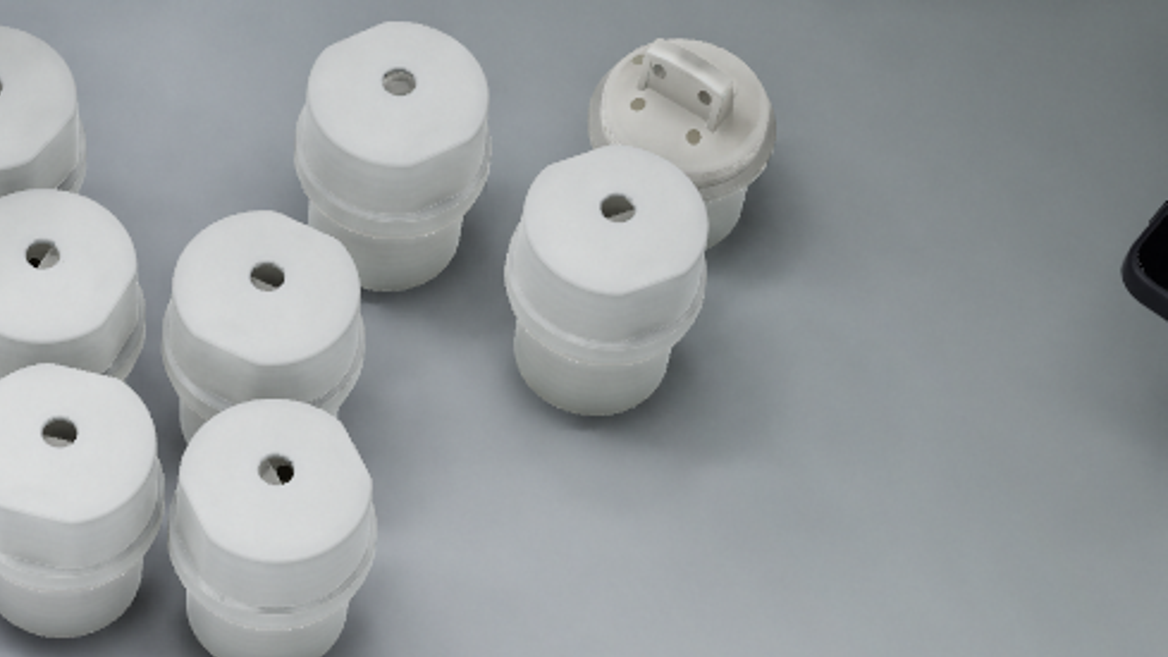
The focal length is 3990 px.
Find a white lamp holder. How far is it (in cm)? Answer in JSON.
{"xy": [634, 299], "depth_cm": 97.8}
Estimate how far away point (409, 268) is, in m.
1.036
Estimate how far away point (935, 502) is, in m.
1.017
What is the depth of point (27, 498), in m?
0.936
